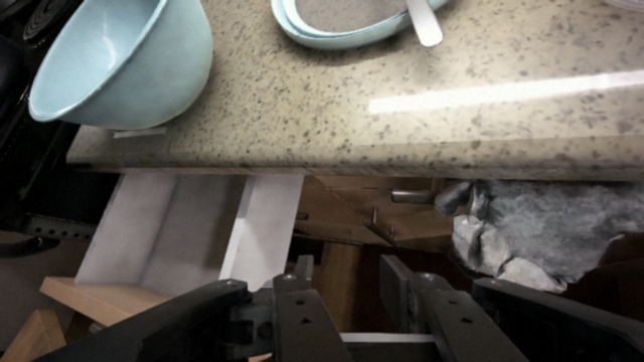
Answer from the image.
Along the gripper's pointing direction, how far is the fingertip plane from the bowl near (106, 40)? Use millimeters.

144 millimeters

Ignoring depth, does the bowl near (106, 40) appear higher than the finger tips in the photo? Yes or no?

Yes

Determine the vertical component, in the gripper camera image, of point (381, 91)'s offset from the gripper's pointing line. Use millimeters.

Up: 110 millimeters

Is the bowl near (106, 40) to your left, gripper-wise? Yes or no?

Yes

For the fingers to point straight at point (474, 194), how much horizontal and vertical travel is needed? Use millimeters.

Right: 91 millimeters and up: 41 millimeters

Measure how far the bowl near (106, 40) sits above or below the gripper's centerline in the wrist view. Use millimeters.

Up: 207 millimeters

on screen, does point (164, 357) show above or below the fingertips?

Below

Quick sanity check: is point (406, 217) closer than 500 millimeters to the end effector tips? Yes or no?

Yes

